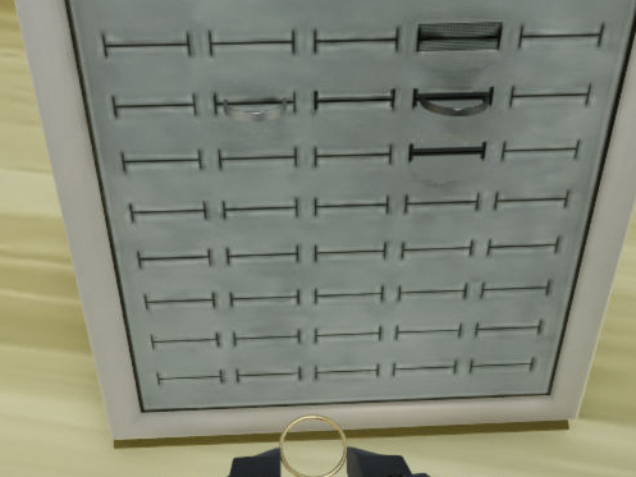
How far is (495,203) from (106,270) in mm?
136

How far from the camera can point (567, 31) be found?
0.220m

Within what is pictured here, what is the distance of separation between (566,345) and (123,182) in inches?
6.97

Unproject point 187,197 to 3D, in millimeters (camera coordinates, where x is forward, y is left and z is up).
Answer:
(242, 43, 14)

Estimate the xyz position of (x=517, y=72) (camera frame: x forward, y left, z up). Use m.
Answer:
(0.226, -0.061, 0.051)

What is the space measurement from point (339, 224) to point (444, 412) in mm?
99

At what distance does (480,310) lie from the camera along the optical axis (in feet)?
0.904

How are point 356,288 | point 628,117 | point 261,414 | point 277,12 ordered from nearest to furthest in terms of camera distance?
point 277,12 < point 628,117 < point 356,288 < point 261,414

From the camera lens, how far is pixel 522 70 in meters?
0.225

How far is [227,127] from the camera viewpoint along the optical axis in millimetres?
229

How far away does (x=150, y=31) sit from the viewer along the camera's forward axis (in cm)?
21.2

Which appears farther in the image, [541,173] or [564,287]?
[564,287]

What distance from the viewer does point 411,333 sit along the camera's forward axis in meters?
0.279

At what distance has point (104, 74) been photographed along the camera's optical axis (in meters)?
0.218

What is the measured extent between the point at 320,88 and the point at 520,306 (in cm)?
11.6

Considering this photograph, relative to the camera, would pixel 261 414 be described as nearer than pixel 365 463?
No

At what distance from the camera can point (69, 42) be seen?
210 millimetres
